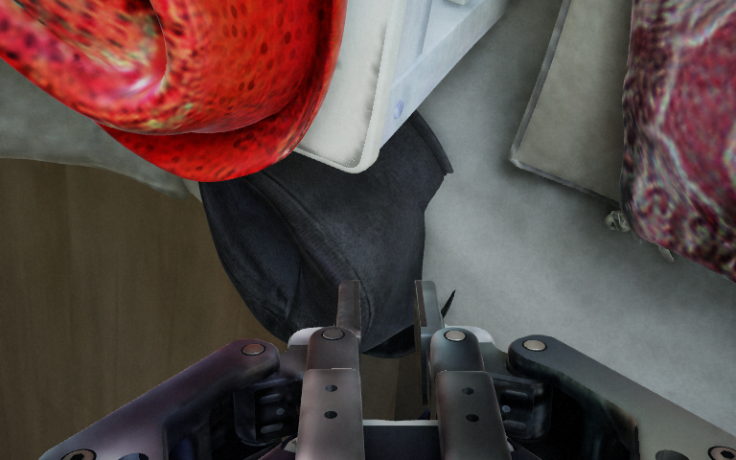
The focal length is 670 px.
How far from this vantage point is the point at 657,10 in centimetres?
32.3

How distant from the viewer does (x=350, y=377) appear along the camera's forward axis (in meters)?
0.139

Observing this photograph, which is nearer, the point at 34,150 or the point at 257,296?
the point at 257,296

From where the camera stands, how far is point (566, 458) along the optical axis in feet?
0.511

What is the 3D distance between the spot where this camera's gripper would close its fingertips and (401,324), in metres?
0.333

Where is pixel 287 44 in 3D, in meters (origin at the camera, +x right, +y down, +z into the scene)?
(-0.028, -0.066, 0.240)

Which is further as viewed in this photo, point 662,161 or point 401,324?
point 401,324

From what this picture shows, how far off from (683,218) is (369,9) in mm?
208

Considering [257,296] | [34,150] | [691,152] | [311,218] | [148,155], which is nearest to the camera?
[148,155]

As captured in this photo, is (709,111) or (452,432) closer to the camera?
(452,432)

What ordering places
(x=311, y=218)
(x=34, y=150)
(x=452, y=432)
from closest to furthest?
1. (x=452, y=432)
2. (x=311, y=218)
3. (x=34, y=150)

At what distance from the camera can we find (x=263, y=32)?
0.228 metres

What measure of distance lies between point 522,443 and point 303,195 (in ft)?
1.037

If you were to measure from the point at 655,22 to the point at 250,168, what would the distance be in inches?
8.19

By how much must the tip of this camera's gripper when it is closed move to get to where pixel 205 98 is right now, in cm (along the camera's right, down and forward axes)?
(-6.1, -6.9, 1.8)

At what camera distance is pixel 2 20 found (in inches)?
9.53

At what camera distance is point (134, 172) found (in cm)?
70.1

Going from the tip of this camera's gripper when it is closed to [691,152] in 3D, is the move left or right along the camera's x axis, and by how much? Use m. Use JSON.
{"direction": "right", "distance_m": 0.151}

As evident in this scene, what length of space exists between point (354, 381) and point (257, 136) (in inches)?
6.78

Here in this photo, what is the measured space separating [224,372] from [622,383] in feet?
0.282

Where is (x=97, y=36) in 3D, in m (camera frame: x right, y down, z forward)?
(-0.094, -0.067, 0.235)

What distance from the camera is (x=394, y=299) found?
506 mm

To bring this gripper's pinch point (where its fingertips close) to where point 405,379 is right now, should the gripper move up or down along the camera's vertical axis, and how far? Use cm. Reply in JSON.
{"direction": "down", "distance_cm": 19.7}

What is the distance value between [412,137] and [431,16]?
0.571 feet

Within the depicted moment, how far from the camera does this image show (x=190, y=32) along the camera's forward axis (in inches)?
8.24

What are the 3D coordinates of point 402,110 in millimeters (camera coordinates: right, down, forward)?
(16, -54, 308)

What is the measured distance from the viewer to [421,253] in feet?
1.752
